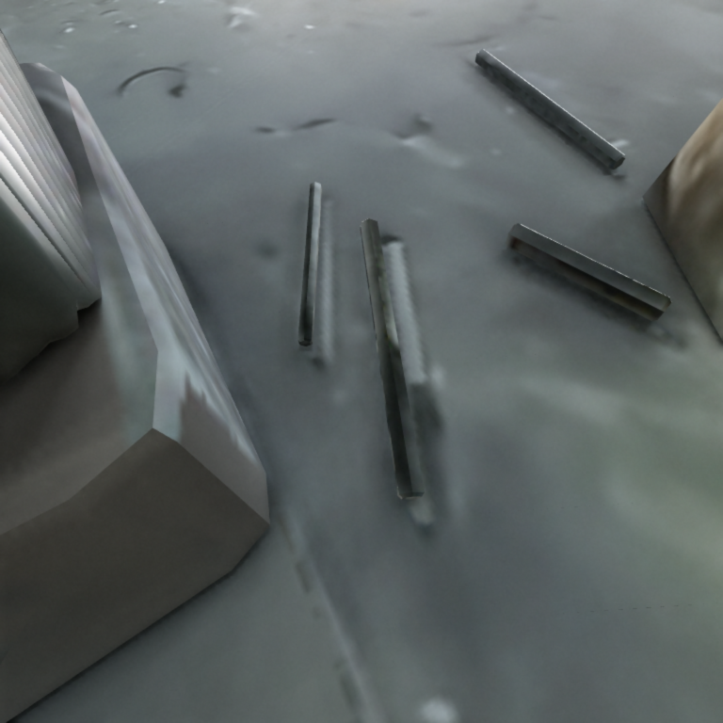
What is the distance between the thin dark rod seen at x=377, y=276 and point x=398, y=369, measured point to point? Answer: around 1.1 inches
What's the distance to the thin dark rod seen at x=377, y=276 from the camera position? Answer: around 4.1 inches
distance from camera to the dark pin seen at x=640, y=296? Answer: around 3.8 inches
What depth would a depth sensor at the camera report for the thin metal rod seen at x=303, y=322? Answer: around 3.9 inches
Which is nearer to us in this shot, point x=107, y=422 or point x=708, y=306? Answer: point x=107, y=422
Looking at this photo, would you say point x=9, y=453 is nearer to the camera than point x=398, y=369? Write 1 for yes and 0 for no. Answer: 1
